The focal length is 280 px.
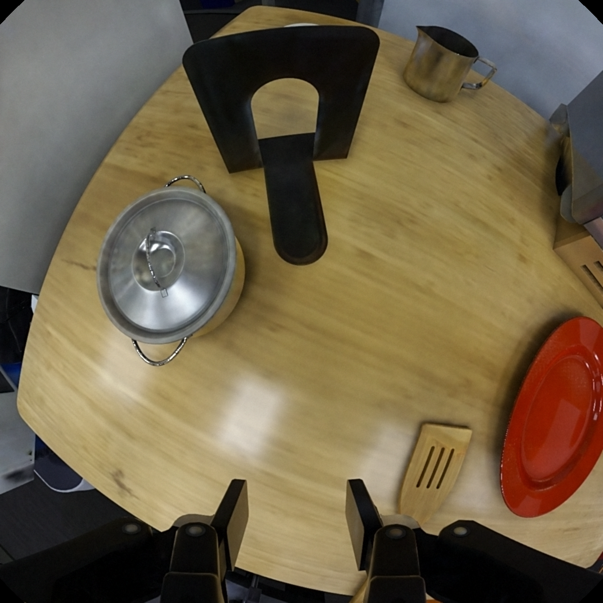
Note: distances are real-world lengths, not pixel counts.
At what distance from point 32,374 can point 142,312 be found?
0.237 metres

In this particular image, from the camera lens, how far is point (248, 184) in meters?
0.252

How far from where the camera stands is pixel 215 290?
190 mm

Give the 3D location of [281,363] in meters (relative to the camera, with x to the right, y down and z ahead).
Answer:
(-0.016, 0.052, 0.234)

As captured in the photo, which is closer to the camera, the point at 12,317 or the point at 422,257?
the point at 422,257

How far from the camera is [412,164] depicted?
25.5 cm

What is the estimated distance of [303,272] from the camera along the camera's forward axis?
242 mm

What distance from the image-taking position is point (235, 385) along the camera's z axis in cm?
23.2

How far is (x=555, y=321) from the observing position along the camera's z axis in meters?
0.238

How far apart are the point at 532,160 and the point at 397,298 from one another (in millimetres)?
302

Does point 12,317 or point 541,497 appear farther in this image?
point 12,317

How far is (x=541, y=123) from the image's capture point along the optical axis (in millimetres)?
271

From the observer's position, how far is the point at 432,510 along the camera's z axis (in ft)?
0.676

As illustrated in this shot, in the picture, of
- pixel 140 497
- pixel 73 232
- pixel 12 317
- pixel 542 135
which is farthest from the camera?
pixel 12 317

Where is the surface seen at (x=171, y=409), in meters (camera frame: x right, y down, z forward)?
(-0.120, 0.100, 0.229)

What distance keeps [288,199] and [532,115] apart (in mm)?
437

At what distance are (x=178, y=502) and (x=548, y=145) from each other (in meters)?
0.673
